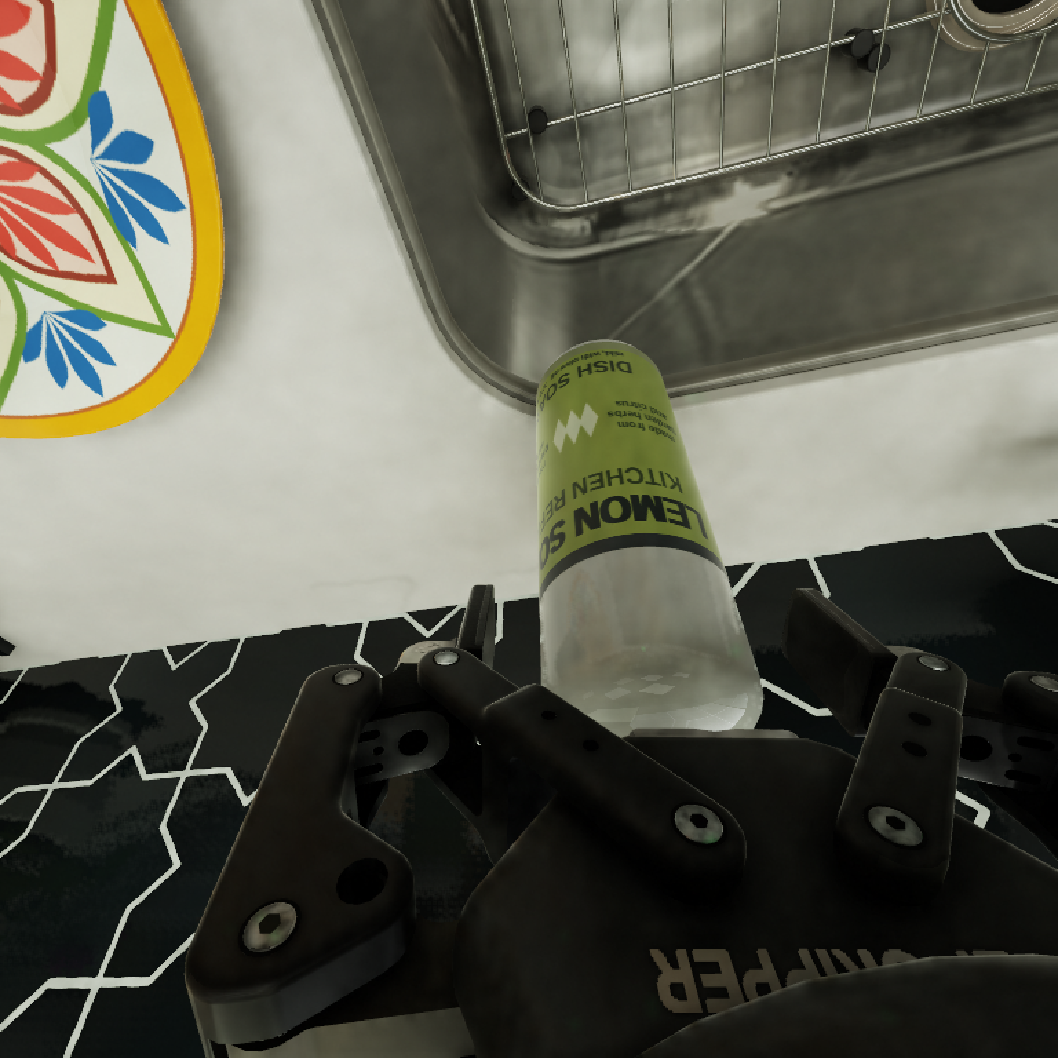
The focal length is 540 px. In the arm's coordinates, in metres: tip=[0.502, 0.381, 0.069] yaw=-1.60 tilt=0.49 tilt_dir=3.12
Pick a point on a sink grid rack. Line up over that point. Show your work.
Sink grid rack: at (871, 53)
Spot straight below the gripper: (596, 377)
Gap right in the image ~ 0.187 m
Gap up in the image ~ 0.102 m
Image right, in the arm's axes = (cos(yaw), sin(yaw)) = (cos(-1.60), sin(-1.60)) = (-0.029, -1.000)
Image up, in the arm's axes = (-sin(yaw), cos(yaw)) = (1.000, -0.029)
Move = gap right * image right + gap up * image up = 0.187 * (-0.029, -1.000) + 0.102 * (1.000, -0.029) = (0.097, -0.190) m
New position = tip + move = (0.502, 0.381) + (0.097, -0.190) = (0.599, 0.191) m
Length of the move = sqrt(0.097**2 + (-0.190)**2) = 0.213 m
Lined up before the move (within 0.02 m)? 0.213 >= 0.02, so no
